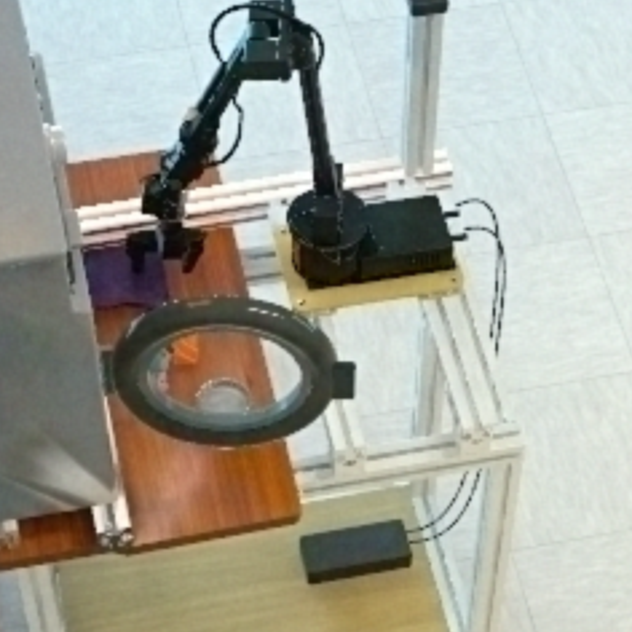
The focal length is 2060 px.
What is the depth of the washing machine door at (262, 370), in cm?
221.6
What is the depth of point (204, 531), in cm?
239.3
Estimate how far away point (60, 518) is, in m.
2.397
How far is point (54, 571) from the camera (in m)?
3.078
